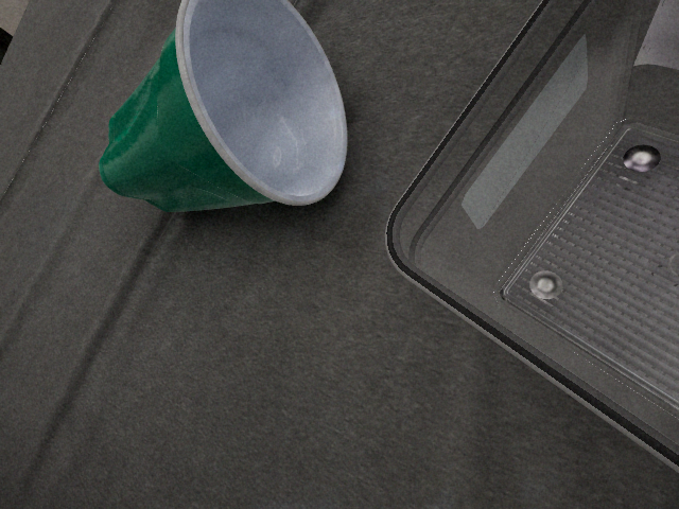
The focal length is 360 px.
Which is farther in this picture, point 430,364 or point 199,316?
point 199,316

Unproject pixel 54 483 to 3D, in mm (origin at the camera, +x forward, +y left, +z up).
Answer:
(231, 182, -146)

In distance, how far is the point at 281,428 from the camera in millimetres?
173

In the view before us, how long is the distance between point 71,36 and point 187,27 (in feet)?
1.381

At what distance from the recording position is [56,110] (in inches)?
14.67

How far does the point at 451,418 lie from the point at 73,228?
0.323m

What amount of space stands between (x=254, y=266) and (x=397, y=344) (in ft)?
0.310

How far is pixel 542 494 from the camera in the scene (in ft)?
0.407

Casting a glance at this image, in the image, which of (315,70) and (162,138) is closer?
(162,138)

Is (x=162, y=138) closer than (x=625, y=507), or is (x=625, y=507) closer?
(x=625, y=507)

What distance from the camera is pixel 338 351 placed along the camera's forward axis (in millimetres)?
171

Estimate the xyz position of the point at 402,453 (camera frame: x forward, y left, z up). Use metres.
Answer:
(0.147, -0.026, -0.081)

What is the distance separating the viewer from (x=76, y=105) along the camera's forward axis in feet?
1.189

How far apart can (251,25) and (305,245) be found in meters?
0.111

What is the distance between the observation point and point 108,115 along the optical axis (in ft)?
1.083

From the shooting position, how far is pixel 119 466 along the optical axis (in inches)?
8.32

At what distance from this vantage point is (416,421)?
0.148 meters
